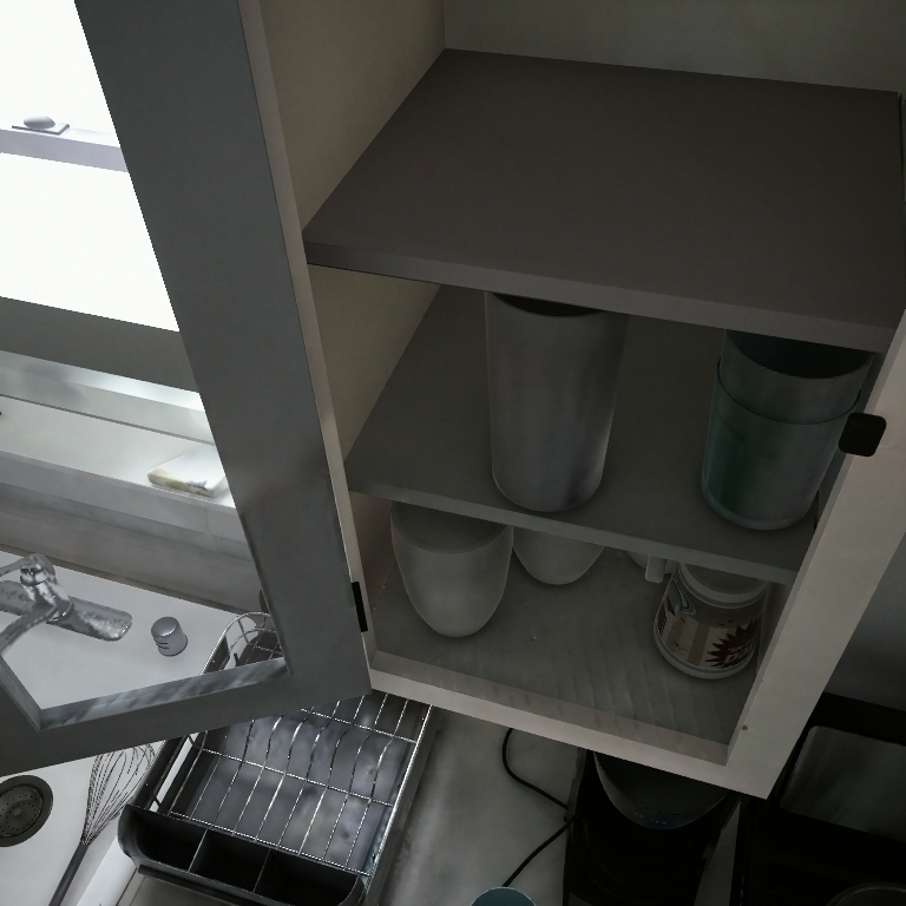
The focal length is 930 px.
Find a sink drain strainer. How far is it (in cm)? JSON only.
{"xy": [15, 814], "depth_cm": 146.0}
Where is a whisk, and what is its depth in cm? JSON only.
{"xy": [66, 880], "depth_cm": 134.4}
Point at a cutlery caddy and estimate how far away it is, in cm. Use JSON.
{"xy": [236, 865], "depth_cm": 114.6}
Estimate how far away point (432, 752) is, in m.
1.301
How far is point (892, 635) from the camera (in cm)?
107.9
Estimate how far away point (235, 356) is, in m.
0.506
